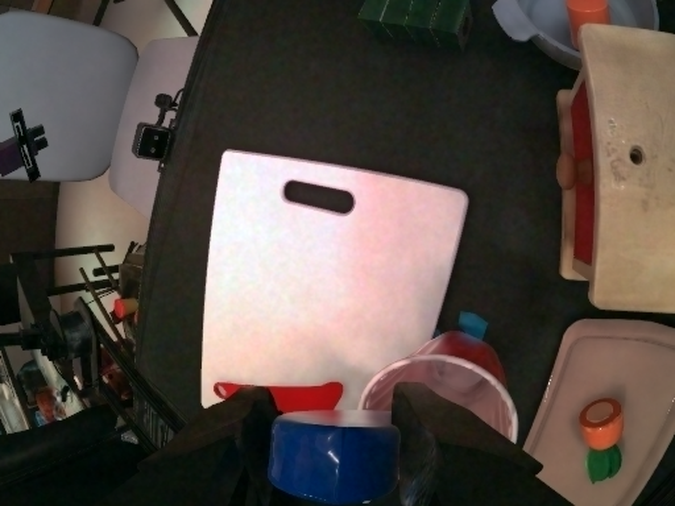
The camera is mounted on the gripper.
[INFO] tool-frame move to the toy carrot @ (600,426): 20.3 cm to the right, then 11.5 cm down, then 8.1 cm forward
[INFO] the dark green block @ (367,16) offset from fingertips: 2.5 cm to the right, then 20.2 cm up, then 20.7 cm forward
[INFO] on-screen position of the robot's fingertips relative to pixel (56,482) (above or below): above
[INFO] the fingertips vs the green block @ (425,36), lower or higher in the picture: lower
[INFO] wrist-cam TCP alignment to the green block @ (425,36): 7.4 cm to the right, then 18.3 cm up
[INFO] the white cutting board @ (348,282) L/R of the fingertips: right
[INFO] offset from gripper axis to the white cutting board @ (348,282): 1.0 cm to the right, then 3.7 cm down
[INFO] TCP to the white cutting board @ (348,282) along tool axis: 22.8 cm
